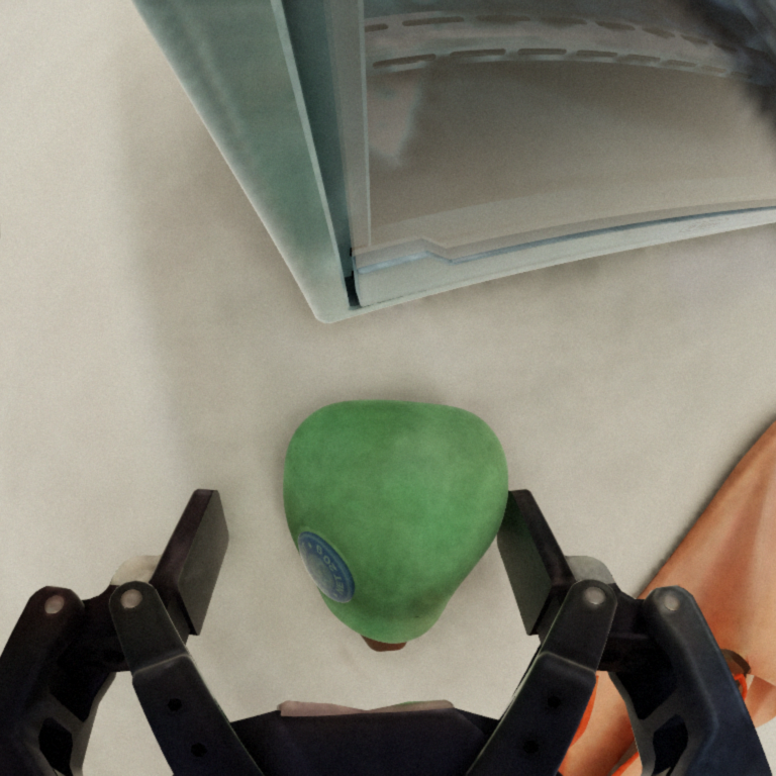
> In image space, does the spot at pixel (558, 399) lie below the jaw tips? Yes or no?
no
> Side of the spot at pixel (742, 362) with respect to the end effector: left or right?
right
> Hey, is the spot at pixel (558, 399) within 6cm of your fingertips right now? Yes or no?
no
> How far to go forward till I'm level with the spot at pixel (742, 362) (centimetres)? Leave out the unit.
4.0
